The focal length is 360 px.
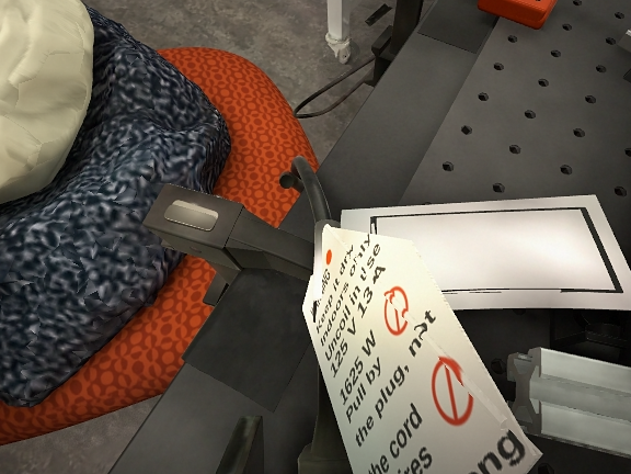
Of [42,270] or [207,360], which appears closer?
[207,360]

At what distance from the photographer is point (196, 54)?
0.574 metres

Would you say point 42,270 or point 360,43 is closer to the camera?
point 42,270

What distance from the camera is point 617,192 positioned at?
0.164m

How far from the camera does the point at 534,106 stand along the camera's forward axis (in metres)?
0.184

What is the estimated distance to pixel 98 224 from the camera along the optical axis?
36.6cm

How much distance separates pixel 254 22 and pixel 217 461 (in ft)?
4.957

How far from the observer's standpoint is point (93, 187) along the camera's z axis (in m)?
0.372

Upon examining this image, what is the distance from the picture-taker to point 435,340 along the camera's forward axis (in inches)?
2.39

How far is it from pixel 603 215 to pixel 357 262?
3.92 inches

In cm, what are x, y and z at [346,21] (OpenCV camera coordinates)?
(10.0, -66.5, 112.0)

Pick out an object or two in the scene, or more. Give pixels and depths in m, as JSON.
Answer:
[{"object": "white warning tag", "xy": [399, 358], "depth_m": 0.071}, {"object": "dark grey clamp", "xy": [173, 214], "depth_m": 0.130}]

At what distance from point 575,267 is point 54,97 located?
0.435 metres

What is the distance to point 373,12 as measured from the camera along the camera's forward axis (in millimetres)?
1351

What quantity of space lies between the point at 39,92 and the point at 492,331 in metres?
0.414

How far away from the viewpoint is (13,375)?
0.361 m

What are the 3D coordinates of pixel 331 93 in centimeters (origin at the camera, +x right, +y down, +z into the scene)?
(5.6, -47.1, 119.8)

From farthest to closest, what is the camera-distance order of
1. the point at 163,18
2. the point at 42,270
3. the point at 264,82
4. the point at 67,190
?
the point at 163,18 → the point at 264,82 → the point at 67,190 → the point at 42,270
